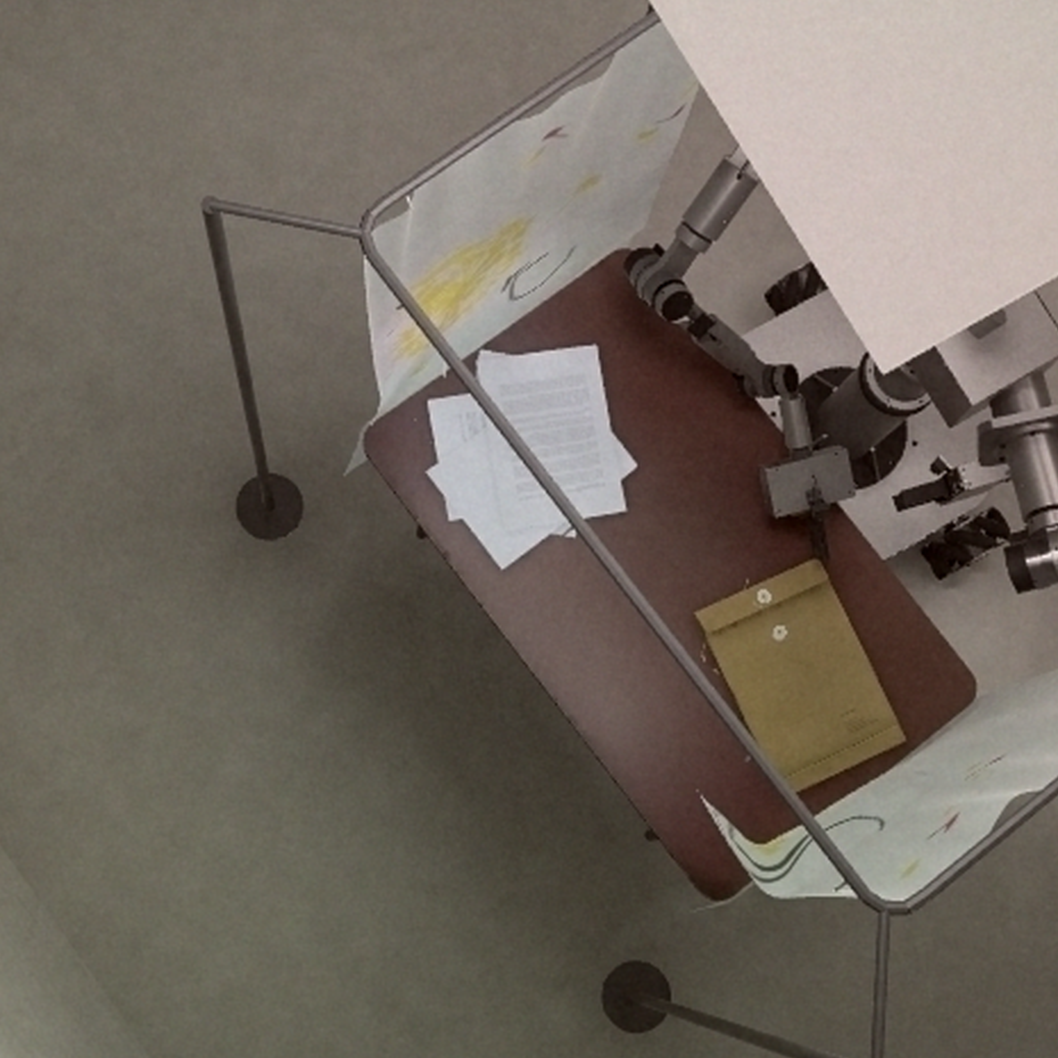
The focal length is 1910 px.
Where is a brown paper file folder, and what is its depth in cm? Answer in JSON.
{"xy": [788, 658], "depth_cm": 320.1}
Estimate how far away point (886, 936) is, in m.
2.10
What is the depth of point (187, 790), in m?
3.80
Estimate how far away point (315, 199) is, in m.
4.09
